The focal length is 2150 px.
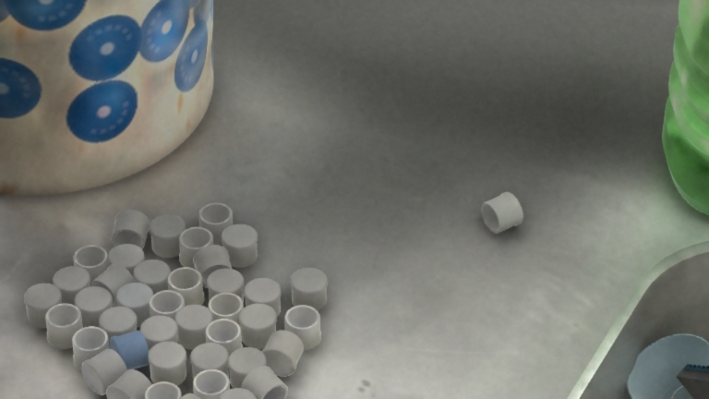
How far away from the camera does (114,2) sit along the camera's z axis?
1.201m

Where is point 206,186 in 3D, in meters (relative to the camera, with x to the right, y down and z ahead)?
(-0.089, -0.008, 1.288)

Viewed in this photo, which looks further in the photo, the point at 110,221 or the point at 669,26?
the point at 669,26

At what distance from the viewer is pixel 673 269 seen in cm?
124.5

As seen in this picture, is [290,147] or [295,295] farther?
[290,147]

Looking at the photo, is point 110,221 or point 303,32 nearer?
point 110,221

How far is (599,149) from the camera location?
1315 millimetres

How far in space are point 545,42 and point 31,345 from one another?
0.410 metres

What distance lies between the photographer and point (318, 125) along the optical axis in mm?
1331

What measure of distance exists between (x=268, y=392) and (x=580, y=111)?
1.011 feet

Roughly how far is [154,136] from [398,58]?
0.183 m

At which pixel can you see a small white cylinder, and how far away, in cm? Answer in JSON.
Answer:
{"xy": [279, 357], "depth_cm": 116.1}

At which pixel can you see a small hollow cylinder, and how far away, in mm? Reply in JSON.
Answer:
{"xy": [493, 210], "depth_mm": 1246}

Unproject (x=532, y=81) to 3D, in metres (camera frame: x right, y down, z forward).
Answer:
(0.113, -0.075, 1.364)

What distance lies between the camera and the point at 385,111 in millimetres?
1342

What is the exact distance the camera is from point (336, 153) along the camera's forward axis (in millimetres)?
1311

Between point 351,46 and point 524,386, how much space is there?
31.6 cm

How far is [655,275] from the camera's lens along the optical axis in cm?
123.5

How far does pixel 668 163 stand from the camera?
1.282m
